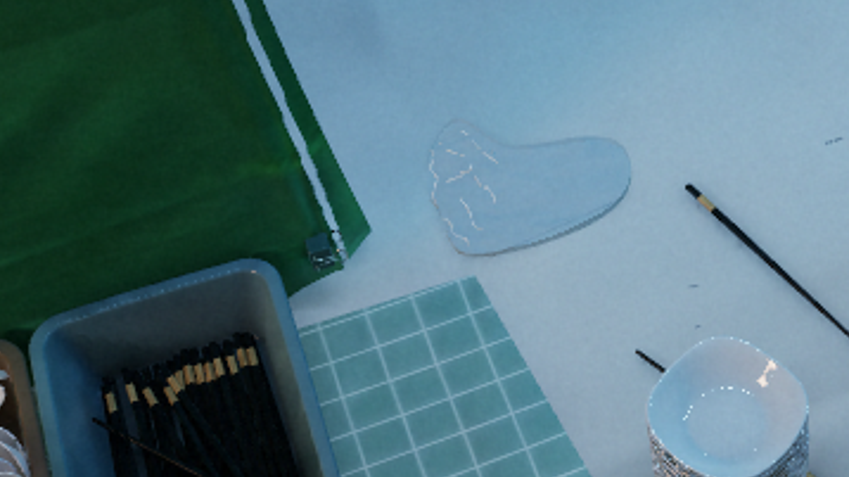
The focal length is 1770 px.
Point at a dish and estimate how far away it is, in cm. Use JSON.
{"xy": [755, 404], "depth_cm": 153.3}
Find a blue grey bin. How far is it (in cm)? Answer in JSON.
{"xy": [100, 345], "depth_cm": 163.5}
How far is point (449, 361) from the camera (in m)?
1.679
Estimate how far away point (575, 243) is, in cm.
175.6
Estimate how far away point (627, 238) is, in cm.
175.8
